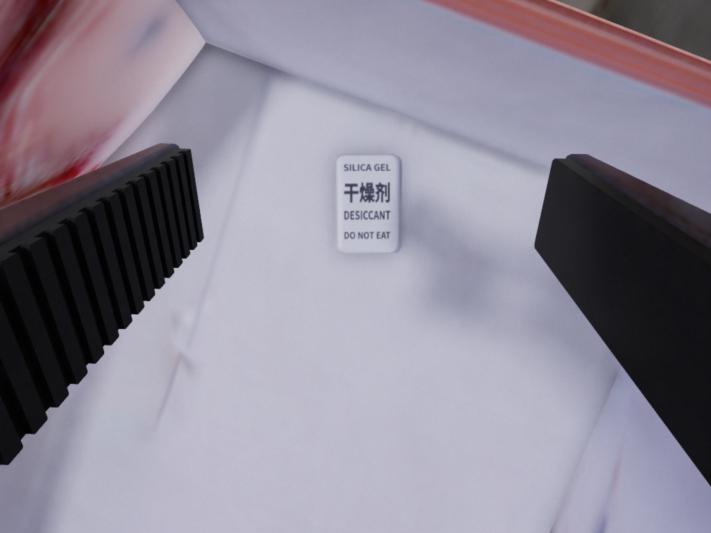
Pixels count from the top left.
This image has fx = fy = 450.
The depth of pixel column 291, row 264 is 20.8 centimeters.
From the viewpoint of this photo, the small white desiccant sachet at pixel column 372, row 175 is 20.0 centimeters away.
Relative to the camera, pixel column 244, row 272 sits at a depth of 20.9 centimeters.
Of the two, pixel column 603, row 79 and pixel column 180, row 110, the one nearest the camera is pixel column 603, row 79.
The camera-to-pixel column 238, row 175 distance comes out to 20.5 centimeters.
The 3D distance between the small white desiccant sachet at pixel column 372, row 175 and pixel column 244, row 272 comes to 7.4 centimeters.
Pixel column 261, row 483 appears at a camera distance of 21.9 centimeters.
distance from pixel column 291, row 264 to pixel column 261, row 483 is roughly 10.8 centimeters
